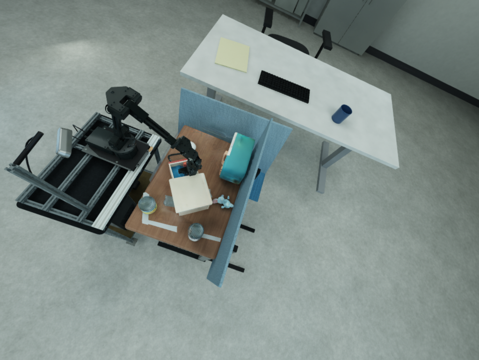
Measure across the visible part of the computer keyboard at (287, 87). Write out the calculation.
True span: about 35.5 cm
Opposite edges: (259, 76), (309, 96)
Apparent span = sqrt((309 - 259)^2 + (96 - 76)^2) = 54 px
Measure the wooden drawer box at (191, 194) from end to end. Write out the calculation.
True span: about 16.6 cm
Opposite edges: (187, 175), (195, 212)
Apparent span = sqrt((195 - 187)^2 + (212 - 175)^2) = 38 px
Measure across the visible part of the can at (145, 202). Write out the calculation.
True span: about 8.0 cm
Opposite edges: (143, 196), (151, 213)
Apparent span = sqrt((151 - 143)^2 + (213 - 196)^2) = 19 px
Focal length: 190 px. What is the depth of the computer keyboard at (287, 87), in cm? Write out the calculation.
Depth = focal length * true span / apparent span = 190 * 35.5 / 54 = 124.9 cm
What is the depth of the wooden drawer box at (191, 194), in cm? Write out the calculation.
Depth = focal length * true span / apparent span = 190 * 16.6 / 38 = 83.0 cm
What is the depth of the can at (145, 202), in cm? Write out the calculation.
Depth = focal length * true span / apparent span = 190 * 8.0 / 19 = 80.0 cm
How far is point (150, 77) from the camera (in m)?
1.95
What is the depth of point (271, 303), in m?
1.39
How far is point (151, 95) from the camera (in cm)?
186.7
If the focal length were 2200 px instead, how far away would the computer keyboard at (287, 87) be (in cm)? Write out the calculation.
Depth = focal length * true span / apparent span = 2200 * 35.5 / 54 = 1446.3 cm
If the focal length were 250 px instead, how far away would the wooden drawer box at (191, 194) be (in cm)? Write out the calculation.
Depth = focal length * true span / apparent span = 250 * 16.6 / 38 = 109.2 cm
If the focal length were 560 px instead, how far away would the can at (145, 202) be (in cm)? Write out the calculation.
Depth = focal length * true span / apparent span = 560 * 8.0 / 19 = 235.8 cm
